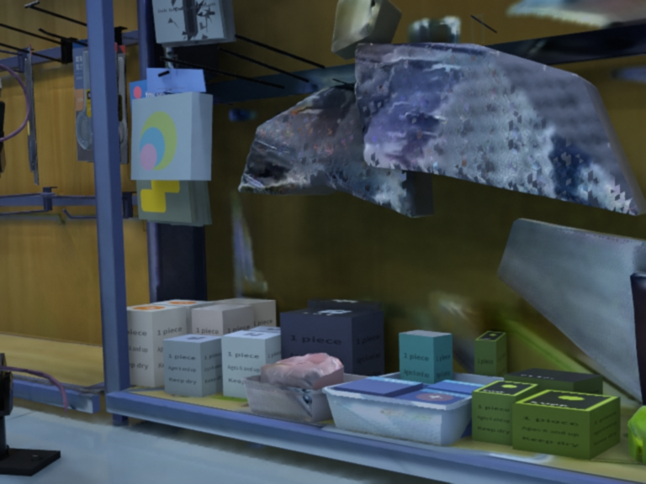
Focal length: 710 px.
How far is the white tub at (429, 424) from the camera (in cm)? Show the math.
True size ≈ 19.4 cm
Edge pixels: (330, 408), (469, 421)
Size in the image = √((469 - 330)² + (421 - 408)²) = 140 px
Distance from the camera = focal length × true size / size in the image = 710 × 19.4 / 140 = 98.4 cm
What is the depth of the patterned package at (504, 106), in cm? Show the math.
True size ≈ 37.0 cm
Edge pixels: (355, 79), (613, 127)
Size in the image = √((613 - 355)² + (127 - 79)²) = 262 px
Distance from the camera = focal length × true size / size in the image = 710 × 37.0 / 262 = 100.3 cm
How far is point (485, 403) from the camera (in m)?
0.93
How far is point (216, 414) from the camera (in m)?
1.09
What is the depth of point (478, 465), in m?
0.86
